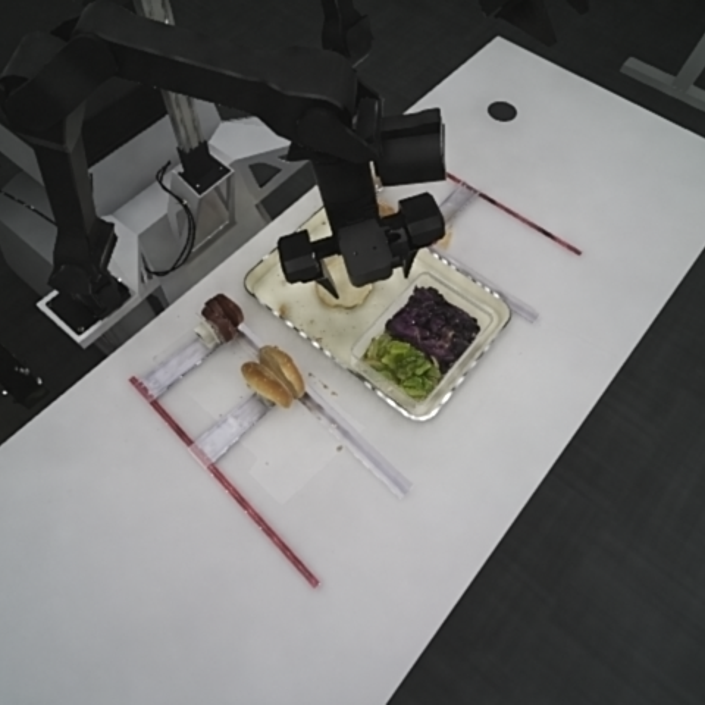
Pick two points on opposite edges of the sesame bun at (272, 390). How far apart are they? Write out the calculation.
Real span ~ 8.8 cm
Edges: (244, 362), (289, 408)
Span in the image = sqrt((289 - 244)**2 + (408 - 362)**2) = 64 px
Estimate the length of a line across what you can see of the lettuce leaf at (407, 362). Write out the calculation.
Real span ~ 6.2 cm
Edges: (388, 345), (420, 374)
Span in the image = sqrt((420 - 388)**2 + (374 - 345)**2) = 43 px
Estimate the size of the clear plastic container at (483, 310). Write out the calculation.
Real span ~ 19.8 cm
Edges: (378, 387), (459, 289)
Span in the image = sqrt((459 - 378)**2 + (387 - 289)**2) = 127 px
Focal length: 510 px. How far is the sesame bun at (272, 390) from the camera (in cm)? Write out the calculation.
Depth = focal length * real span / span in the image = 510 * 8.8 / 64 = 70.1 cm
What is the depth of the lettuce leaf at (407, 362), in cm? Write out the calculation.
Depth = focal length * real span / span in the image = 510 * 6.2 / 43 = 73.5 cm
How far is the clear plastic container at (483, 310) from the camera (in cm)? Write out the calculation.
Depth = focal length * real span / span in the image = 510 * 19.8 / 127 = 79.5 cm
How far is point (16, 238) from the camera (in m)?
1.239
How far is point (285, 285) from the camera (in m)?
0.843
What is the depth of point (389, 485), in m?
0.700
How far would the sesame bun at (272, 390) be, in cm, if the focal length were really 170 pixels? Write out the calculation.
Depth = focal length * real span / span in the image = 170 * 8.8 / 64 = 23.4 cm
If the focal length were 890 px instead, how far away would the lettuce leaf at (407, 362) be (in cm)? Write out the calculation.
Depth = focal length * real span / span in the image = 890 * 6.2 / 43 = 128.3 cm
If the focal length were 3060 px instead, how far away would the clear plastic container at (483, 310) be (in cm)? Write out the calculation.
Depth = focal length * real span / span in the image = 3060 * 19.8 / 127 = 477.1 cm
